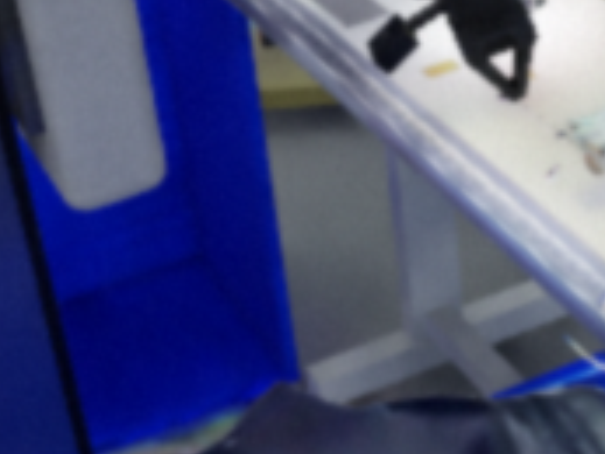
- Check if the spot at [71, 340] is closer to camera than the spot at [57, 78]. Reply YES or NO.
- NO.
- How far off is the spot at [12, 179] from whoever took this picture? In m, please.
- 1.35m.
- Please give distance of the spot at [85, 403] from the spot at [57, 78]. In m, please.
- 1.19m.
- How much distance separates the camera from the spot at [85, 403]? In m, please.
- 2.40m.
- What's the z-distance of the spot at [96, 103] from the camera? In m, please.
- 1.30m.
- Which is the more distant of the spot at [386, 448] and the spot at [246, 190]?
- The spot at [246, 190].
